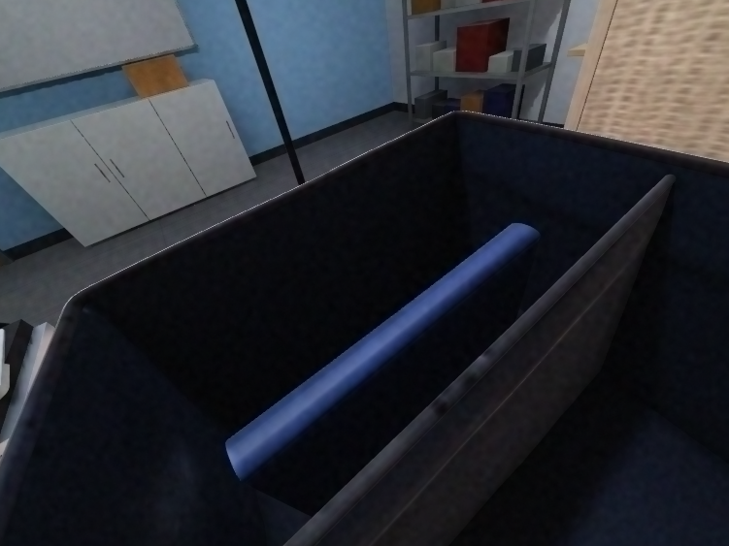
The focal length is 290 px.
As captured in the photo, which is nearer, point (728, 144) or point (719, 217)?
point (719, 217)

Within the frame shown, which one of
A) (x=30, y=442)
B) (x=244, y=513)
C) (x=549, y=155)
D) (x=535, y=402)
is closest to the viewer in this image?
(x=30, y=442)

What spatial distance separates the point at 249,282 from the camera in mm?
212

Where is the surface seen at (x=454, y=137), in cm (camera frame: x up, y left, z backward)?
(13.6, -9.0, -28.5)

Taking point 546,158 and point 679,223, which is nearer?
point 679,223

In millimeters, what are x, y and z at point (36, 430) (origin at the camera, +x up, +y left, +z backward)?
(-56, 118, -102)

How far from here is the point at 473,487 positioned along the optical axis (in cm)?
16.1

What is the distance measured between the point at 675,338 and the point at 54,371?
34.7 centimetres

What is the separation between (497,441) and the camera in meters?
0.152

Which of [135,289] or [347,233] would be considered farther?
[347,233]

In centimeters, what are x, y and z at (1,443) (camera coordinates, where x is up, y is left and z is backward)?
(-18.2, 38.7, -30.5)

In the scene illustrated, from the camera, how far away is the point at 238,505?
0.634ft

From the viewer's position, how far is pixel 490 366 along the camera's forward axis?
10.0cm

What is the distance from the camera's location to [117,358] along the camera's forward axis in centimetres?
15.7

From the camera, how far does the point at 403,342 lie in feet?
0.472

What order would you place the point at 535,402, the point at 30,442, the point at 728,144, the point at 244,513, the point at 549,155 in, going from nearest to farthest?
1. the point at 30,442
2. the point at 535,402
3. the point at 244,513
4. the point at 549,155
5. the point at 728,144

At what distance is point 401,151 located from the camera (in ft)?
0.824

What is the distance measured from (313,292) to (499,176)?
7.86 inches

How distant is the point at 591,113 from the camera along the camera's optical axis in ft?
1.479

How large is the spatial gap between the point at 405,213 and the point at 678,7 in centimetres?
41.7

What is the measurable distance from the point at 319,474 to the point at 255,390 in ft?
0.447

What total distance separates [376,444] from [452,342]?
83 mm

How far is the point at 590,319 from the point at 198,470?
25.3 centimetres
